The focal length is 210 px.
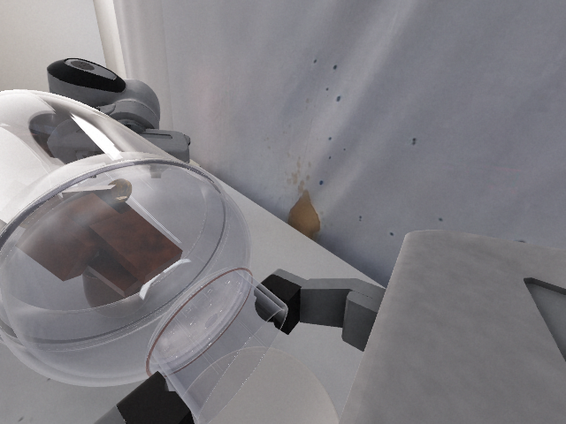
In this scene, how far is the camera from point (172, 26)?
1.00m

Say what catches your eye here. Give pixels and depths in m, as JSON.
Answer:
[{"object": "clear dome", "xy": [141, 230], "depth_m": 0.056}]

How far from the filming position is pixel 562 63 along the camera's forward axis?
0.25 m

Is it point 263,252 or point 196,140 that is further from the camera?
point 196,140

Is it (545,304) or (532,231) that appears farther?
(532,231)

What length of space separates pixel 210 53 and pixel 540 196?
100.6cm

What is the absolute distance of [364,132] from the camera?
422 millimetres

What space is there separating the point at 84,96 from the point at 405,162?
603mm

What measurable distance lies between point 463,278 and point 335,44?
527mm

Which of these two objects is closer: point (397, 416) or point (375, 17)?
point (397, 416)

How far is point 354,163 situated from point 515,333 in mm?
434

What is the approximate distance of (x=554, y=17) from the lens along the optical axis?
0.25m

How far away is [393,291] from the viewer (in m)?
0.07

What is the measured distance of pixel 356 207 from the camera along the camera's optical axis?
1.593ft

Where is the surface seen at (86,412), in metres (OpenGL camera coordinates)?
(-0.194, -0.197, -0.209)

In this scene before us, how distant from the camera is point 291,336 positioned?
30.4 cm

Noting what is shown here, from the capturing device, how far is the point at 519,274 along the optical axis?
7.8 centimetres

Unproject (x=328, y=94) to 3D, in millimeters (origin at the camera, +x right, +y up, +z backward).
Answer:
(103, 267, -479)
